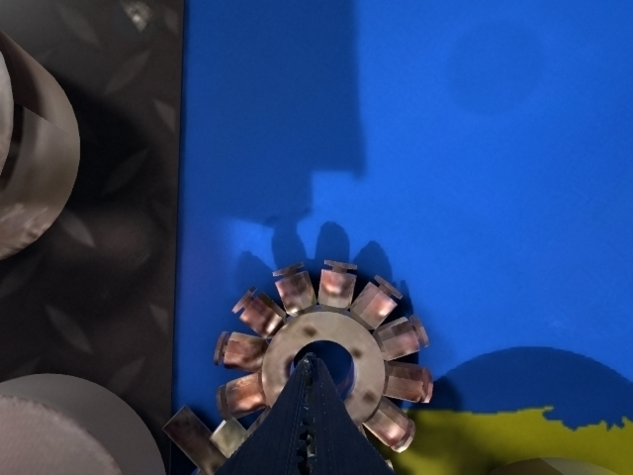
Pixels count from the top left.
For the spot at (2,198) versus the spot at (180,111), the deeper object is the spot at (180,111).
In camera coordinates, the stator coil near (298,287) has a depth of 0.129 m.
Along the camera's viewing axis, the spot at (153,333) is 0.142 m out.
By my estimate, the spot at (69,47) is 0.149 m from the camera.
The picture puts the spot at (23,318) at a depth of 0.142 m.
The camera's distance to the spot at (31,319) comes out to 0.142 m.
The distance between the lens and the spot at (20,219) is 0.125 m.
